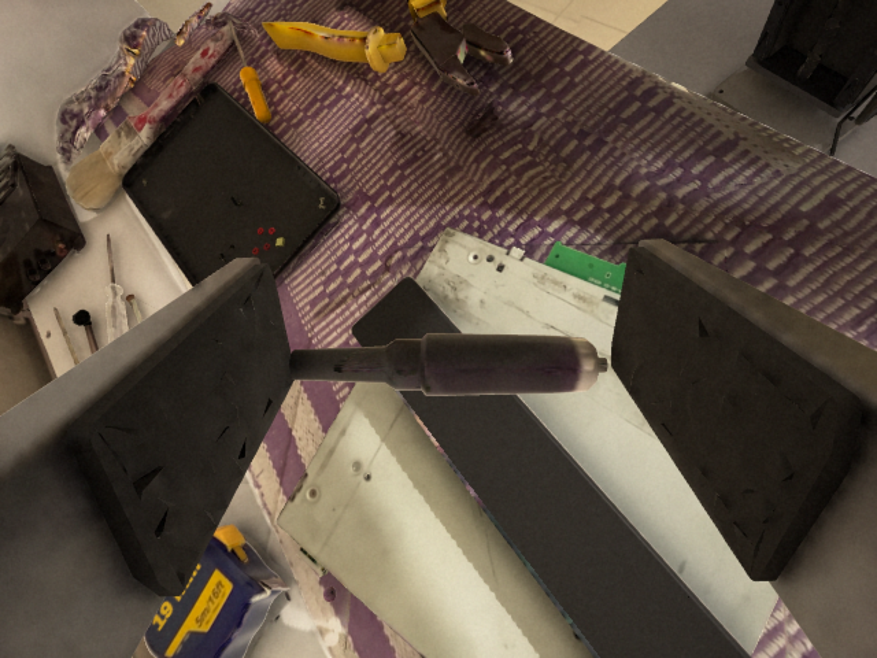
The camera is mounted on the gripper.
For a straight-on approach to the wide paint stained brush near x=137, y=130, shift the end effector 27.2 centimetres left and 1.4 centimetres up.
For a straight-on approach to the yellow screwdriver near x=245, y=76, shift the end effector 15.9 centimetres left and 5.5 centimetres up.
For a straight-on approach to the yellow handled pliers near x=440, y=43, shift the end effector 0.1 centimetres left and 7.0 centimetres up.
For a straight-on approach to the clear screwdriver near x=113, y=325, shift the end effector 25.0 centimetres left and 11.5 centimetres down.
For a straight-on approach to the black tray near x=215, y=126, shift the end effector 19.1 centimetres left and 1.8 centimetres up.
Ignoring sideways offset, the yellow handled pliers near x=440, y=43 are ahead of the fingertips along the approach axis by 26.6 centimetres.
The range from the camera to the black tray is 36.2 centimetres.
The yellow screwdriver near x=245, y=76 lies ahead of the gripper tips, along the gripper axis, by 33.1 centimetres.
